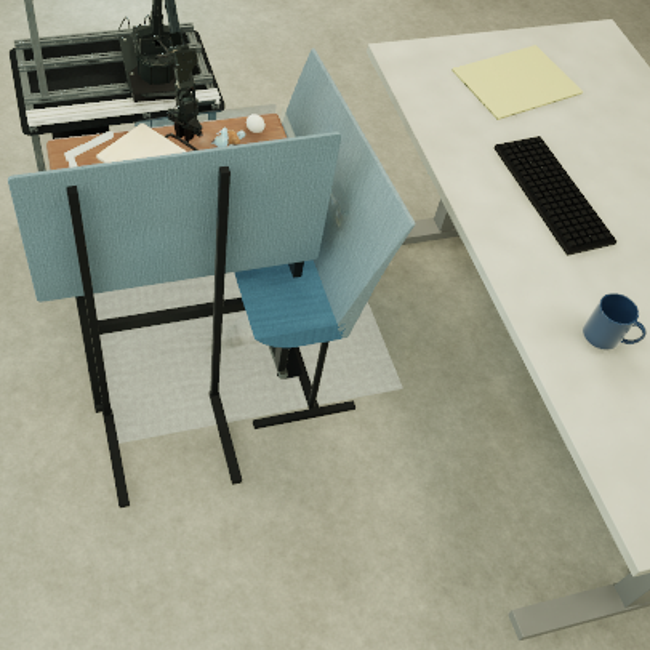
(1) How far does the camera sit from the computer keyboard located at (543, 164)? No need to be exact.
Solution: 208 cm
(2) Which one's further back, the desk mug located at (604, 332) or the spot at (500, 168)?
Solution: The spot at (500, 168)
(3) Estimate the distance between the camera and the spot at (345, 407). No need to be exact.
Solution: 245 cm
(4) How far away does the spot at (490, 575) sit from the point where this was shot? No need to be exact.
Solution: 223 cm
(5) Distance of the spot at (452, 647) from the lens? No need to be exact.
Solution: 211 cm
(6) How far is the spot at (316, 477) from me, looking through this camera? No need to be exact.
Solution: 233 cm
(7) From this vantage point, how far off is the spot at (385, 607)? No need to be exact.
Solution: 214 cm
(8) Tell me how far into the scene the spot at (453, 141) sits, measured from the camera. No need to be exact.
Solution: 212 cm
